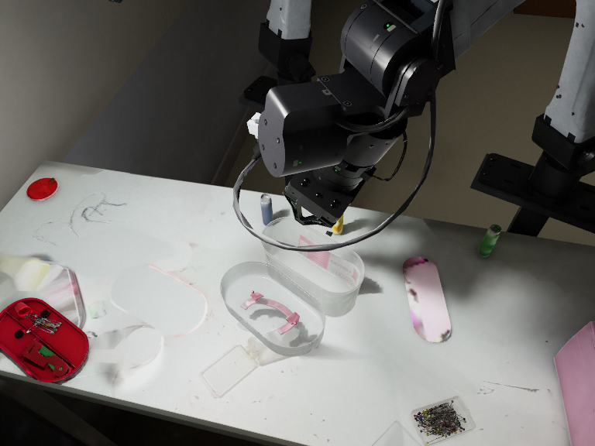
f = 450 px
Q1. Depth of the red oval tray at (63, 341) from the viewer, in meters? Tell me briefly.
A1. Somewhere near 0.575 m.

Q2. How far is the pink oval slab at (422, 290) from where the picture was taken, in meters? Tell me briefly.
A2. Close to 0.610 m.

Q3. Estimate the distance between the camera and the round red disc at (36, 190). Measure in meters. Answer in a sentence.
A3. It's about 0.740 m away.

Q4. How far away does the clear plastic container at (276, 295) sit from the point where this was shot, in meters? Answer in a sentence.
A4. The depth is 0.581 m.

Q5. The spot at (449, 99) is how far from the camera, in meters? Tell me briefly.
A5. Maybe 2.169 m.

Q6. From where this photo was taken, how far away is the spot at (184, 166), in meters? Answer in a sentence.
A6. The camera is 1.456 m from the spot at (184, 166).

Q7. Of the two, the spot at (397, 141) and the spot at (566, 236), which is closest to the camera? Tell me briefly.
A7. the spot at (566, 236)

Q8. camera to the spot at (118, 143) distance pls
Measure in meters. Answer in a sentence.
A8. The depth is 1.077 m.

